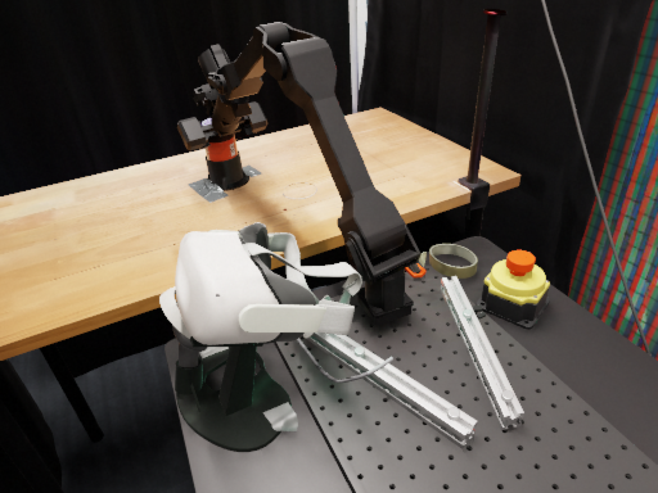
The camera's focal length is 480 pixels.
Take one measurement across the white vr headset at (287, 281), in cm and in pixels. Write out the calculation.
Actual size ≈ 22.7 cm
Opposite edges: (175, 285), (362, 280)
Size in pixels = √((362 − 175)² + (285 − 280)²) = 187 px
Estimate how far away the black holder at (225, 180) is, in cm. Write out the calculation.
Actual size ≈ 8.0 cm
Opposite edges: (208, 174), (242, 169)
Size in pixels = √((242 − 208)² + (174 − 169)²) = 34 px
Depth = focal length × actual size / size in pixels = 480 × 8.0 / 34 = 112.9 cm
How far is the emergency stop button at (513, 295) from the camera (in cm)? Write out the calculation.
Actual size ≈ 10.7 cm
Opposite edges: (504, 319), (532, 254)
Size in pixels = √((532 − 504)² + (319 − 254)²) = 71 px
Depth = focal length × actual size / size in pixels = 480 × 10.7 / 71 = 72.3 cm
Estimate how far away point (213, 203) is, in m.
1.07
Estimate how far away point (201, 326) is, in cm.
49.8
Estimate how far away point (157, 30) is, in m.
1.33
